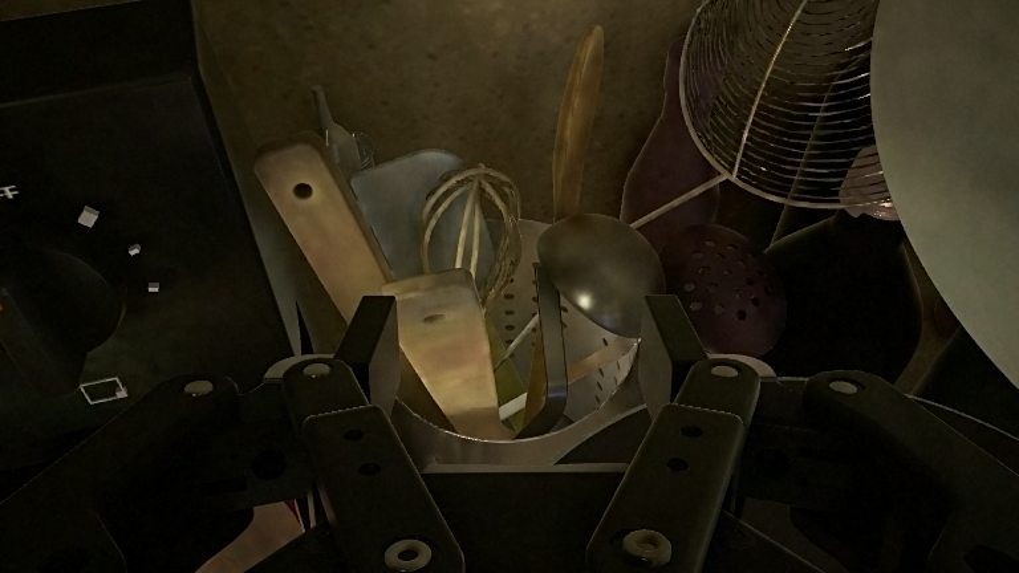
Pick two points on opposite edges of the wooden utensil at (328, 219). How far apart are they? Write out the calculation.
Actual span ≈ 2.6 cm
Endpoints: (295, 240), (356, 203)
Apparent span = √((356 - 295)² + (240 - 203)²) = 71 px
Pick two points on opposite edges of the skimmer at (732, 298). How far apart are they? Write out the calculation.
Actual span ≈ 6.5 cm
Endpoints: (684, 228), (768, 349)
Apparent span = √((768 - 684)² + (349 - 228)²) = 147 px
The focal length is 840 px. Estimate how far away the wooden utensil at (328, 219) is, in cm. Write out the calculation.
Distance = focal length · actual span / apparent span = 840 · 2.6 / 71 = 30.8 cm
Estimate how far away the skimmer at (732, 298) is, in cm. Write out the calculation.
Distance = focal length · actual span / apparent span = 840 · 6.5 / 147 = 37.1 cm
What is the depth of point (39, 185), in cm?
26.2
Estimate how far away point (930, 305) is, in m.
0.583
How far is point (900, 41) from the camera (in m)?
0.228
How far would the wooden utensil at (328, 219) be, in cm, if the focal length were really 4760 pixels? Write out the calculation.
Distance = focal length · actual span / apparent span = 4760 · 2.6 / 71 = 174.3 cm
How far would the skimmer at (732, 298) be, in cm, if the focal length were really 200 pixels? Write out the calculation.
Distance = focal length · actual span / apparent span = 200 · 6.5 / 147 = 8.8 cm
